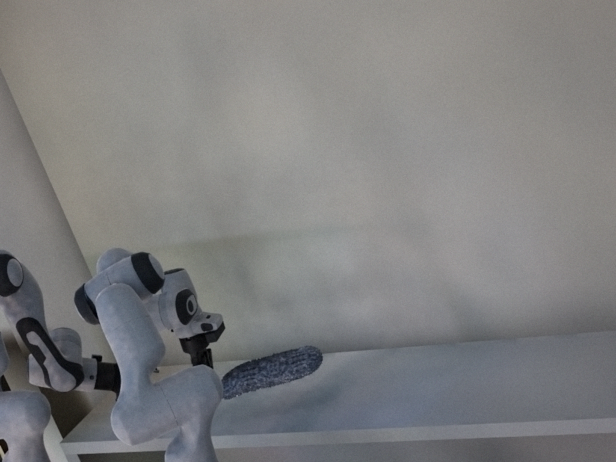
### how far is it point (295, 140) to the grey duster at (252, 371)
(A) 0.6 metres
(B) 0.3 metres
A

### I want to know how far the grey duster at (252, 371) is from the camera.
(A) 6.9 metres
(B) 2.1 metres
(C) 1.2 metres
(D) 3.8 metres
D

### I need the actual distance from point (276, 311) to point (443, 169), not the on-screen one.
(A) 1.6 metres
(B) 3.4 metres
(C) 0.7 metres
C

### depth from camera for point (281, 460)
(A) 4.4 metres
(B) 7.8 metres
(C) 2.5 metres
A

